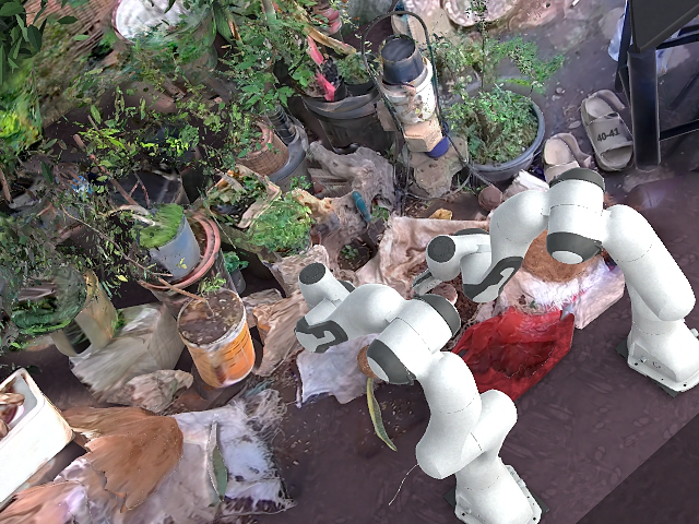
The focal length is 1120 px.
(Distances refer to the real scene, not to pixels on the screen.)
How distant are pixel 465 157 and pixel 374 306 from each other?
983mm

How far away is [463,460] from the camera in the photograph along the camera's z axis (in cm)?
248.9

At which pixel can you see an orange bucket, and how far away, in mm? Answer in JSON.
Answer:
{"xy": [216, 358], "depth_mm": 3012}

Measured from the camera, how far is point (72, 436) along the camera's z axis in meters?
3.169

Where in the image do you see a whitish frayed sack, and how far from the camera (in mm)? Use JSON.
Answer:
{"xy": [198, 493], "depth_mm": 2955}

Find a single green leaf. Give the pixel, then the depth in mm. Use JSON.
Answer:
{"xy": [222, 477], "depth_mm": 2954}

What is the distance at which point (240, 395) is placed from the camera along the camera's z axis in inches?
122.90

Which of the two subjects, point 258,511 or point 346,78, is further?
point 346,78

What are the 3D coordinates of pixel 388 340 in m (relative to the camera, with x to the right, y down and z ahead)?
(0.080, 0.161, 2.301)

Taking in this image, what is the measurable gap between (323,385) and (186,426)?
1.281 feet

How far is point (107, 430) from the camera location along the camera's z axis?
305.6 cm

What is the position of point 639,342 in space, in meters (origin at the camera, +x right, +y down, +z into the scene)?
(0.735, 0.204, 2.844)

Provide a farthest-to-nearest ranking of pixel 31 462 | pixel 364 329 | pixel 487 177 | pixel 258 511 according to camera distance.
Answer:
pixel 487 177 → pixel 31 462 → pixel 258 511 → pixel 364 329

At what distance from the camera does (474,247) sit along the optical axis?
2764 mm

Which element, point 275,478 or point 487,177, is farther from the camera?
point 487,177

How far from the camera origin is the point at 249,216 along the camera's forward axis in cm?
310.2

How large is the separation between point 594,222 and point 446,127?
874 millimetres

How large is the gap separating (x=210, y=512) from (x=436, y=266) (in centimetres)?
88.2

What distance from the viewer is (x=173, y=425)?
9.635 feet

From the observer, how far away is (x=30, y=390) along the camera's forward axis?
303.7 cm

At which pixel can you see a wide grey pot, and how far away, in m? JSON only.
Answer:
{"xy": [495, 128], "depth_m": 3.237}
